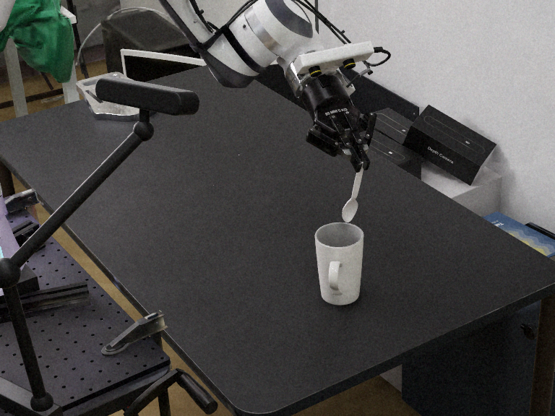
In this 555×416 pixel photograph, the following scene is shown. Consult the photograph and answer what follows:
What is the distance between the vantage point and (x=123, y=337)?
1.62 m

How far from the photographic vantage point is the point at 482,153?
8.532ft

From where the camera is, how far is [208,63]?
5.857 feet

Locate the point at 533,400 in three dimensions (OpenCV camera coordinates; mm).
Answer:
(499, 375, 2048)

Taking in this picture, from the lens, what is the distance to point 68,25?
3.29 m

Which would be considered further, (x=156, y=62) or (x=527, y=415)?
(x=156, y=62)

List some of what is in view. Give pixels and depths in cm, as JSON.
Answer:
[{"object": "white mug", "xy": [340, 259], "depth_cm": 180.4}, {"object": "black box", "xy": [448, 133], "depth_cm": 262.0}, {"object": "white spoon", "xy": [346, 216], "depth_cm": 183.0}]

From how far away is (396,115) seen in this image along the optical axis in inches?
111.07

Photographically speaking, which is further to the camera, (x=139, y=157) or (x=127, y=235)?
(x=139, y=157)

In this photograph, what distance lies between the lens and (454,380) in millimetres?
2509

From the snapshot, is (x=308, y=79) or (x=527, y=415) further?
(x=527, y=415)

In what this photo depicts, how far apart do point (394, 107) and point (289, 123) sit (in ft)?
1.76

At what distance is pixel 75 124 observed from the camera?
2563 mm

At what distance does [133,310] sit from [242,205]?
43.04 inches

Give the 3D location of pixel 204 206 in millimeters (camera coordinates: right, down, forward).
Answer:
(-153, -4, 2190)

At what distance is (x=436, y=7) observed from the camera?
2699 millimetres

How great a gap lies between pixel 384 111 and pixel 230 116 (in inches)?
19.61

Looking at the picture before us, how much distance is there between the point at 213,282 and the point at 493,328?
2.336 ft
